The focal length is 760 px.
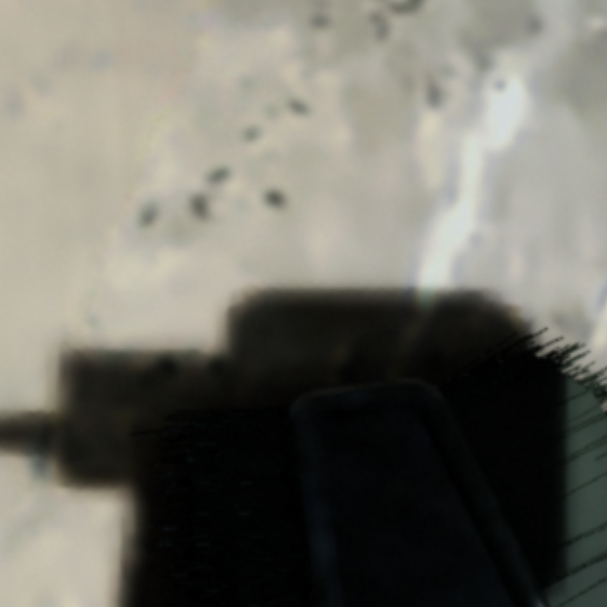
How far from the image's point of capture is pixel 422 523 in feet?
0.30

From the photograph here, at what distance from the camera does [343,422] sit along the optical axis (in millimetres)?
97

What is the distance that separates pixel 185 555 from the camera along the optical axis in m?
0.10

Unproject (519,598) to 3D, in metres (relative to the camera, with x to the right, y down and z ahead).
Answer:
(0.026, 0.036, 0.086)

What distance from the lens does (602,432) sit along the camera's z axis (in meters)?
0.09

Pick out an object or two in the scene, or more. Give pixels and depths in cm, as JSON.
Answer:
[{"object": "black brush", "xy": [511, 507], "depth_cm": 9.1}]

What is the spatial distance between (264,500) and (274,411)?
12 millimetres

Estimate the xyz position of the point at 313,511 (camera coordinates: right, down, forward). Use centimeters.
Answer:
(0.1, 2.6, 9.3)

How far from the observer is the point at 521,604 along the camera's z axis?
0.283ft

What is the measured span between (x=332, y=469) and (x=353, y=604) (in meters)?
0.02

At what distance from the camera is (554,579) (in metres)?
0.09

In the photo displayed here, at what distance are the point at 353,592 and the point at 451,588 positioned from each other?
1.2cm

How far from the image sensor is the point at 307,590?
0.302 ft

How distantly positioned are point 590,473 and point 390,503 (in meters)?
0.03

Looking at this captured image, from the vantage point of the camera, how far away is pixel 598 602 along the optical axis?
8.6cm
